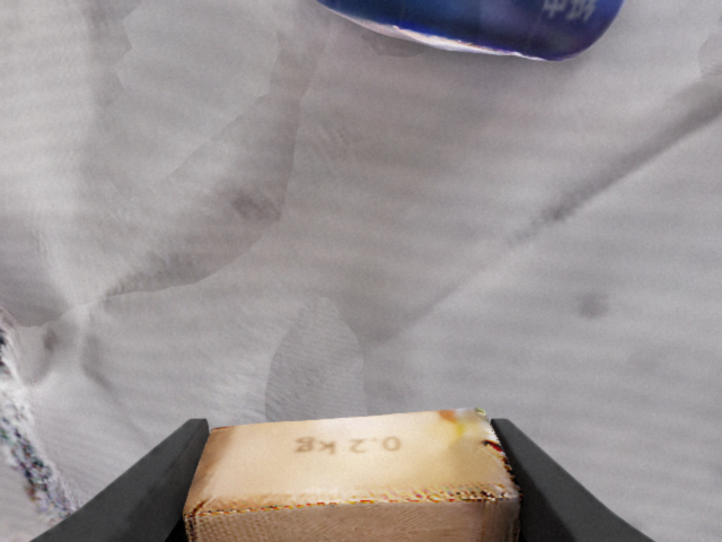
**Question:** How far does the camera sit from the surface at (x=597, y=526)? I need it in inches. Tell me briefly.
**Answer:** Along the camera's viewing axis, the surface at (x=597, y=526) is 2.8 inches out.

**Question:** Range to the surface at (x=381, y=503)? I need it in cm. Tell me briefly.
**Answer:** The distance from the camera to the surface at (x=381, y=503) is 8.6 centimetres.

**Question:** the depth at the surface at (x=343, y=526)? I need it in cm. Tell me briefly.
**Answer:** The camera is separated from the surface at (x=343, y=526) by 8.8 centimetres.

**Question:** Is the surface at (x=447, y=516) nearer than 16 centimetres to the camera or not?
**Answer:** Yes.

